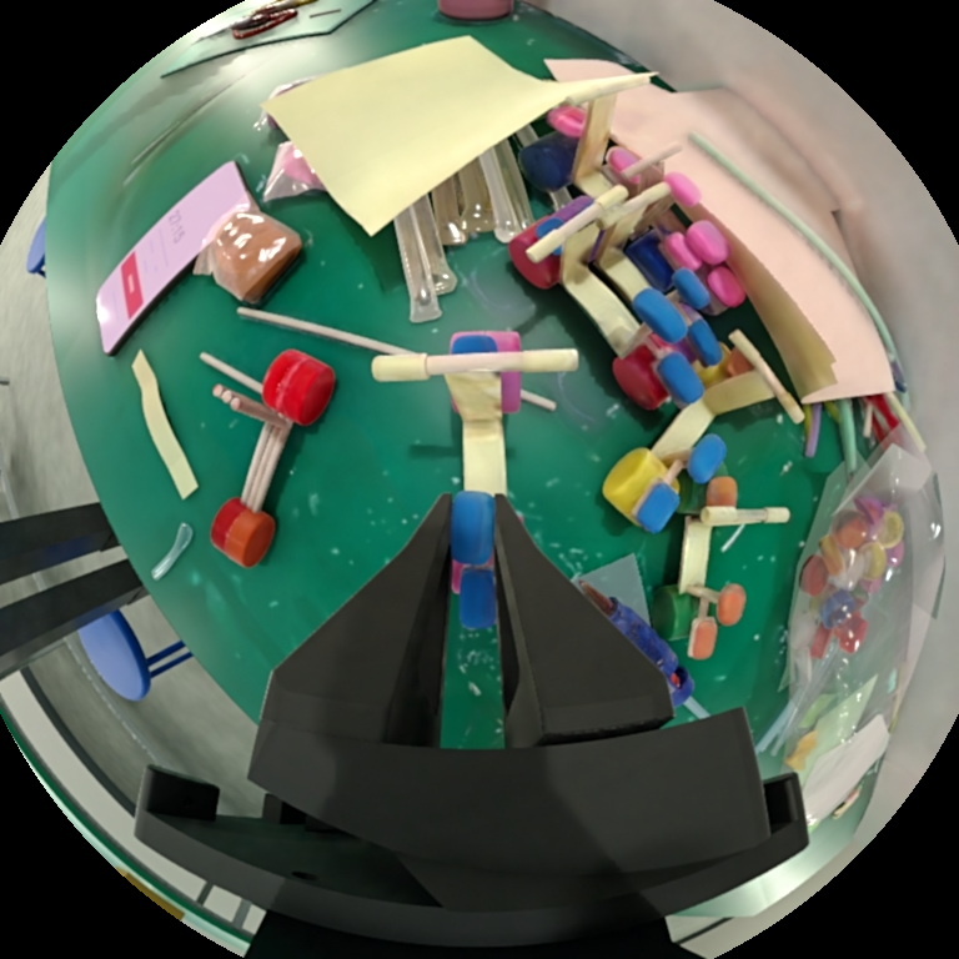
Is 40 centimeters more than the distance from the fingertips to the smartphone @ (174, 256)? Yep.
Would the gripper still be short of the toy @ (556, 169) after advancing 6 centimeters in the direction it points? Yep.
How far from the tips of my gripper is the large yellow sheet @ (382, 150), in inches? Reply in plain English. The large yellow sheet @ (382, 150) is located 8.5 inches from the end effector's fingertips.
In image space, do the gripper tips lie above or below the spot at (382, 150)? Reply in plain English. In the frame, the gripper tips are below the spot at (382, 150).
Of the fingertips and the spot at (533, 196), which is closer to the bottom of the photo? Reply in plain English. The fingertips are nearer the bottom of the photo than the spot at (533, 196).
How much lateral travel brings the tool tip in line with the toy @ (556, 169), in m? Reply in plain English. The left/right displacement of the toy @ (556, 169) relative to the tool tip is 0.043 meters right.
